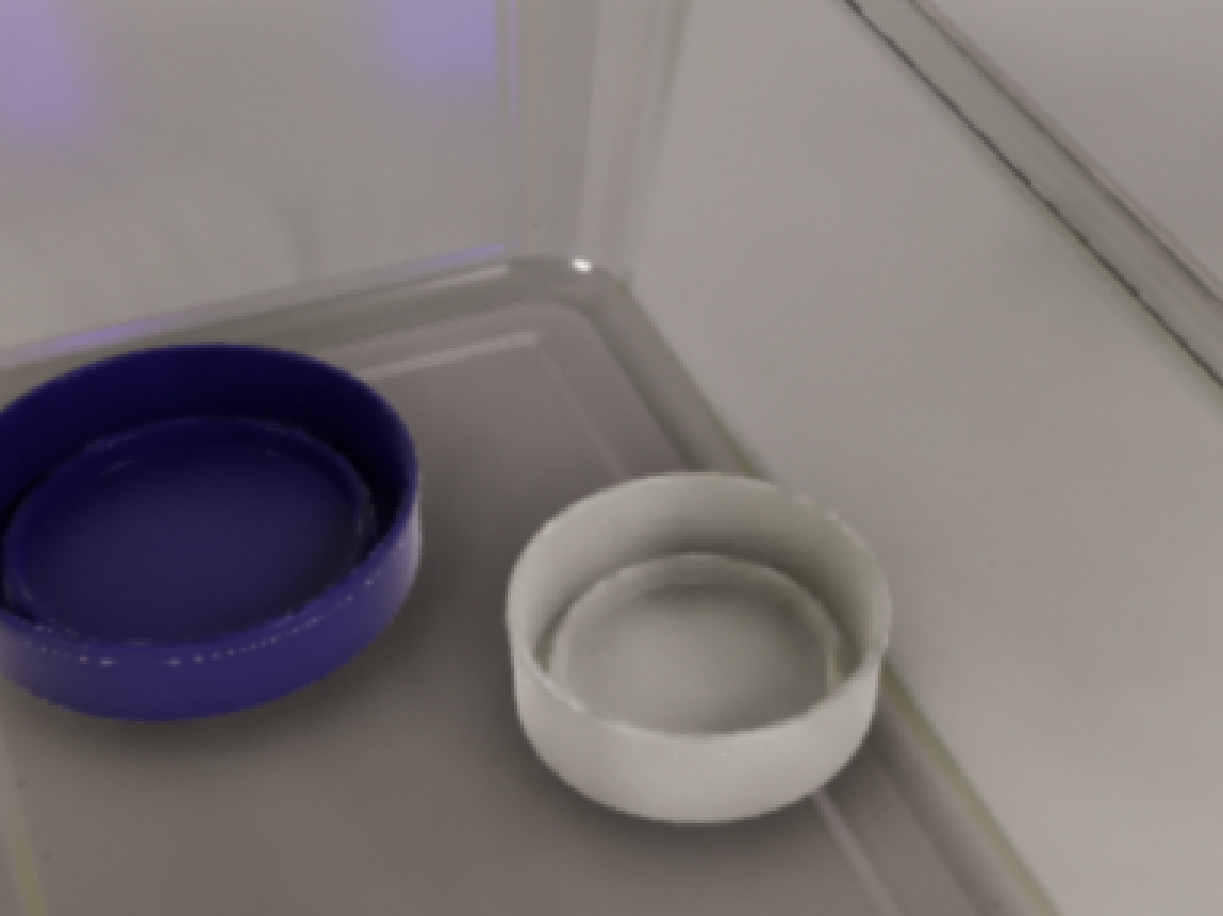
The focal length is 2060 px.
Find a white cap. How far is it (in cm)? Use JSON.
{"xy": [688, 668], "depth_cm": 18.4}
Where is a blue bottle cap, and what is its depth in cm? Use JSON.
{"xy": [135, 489], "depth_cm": 19.6}
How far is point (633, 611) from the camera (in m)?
0.19
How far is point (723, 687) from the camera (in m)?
0.18
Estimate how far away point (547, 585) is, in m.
0.18
